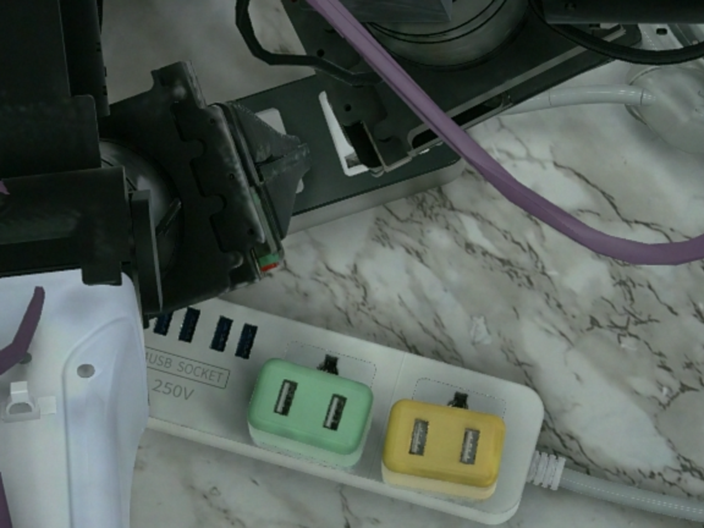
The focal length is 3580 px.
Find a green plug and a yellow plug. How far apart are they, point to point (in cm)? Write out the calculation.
Green plug: at (330, 408), depth ≈ 126.2 cm
Yellow plug: at (466, 449), depth ≈ 126.0 cm
Gap in the image plane ≈ 5.0 cm
Depth gap = 126.2 - 126.0 = 0.2 cm
Distance = √(gap in the image plane² + depth gap²) = √(5.0² + 0.2²) = 5.0 cm
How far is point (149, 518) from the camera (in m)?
1.328
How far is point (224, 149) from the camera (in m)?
1.230
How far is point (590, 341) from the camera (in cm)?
134.7
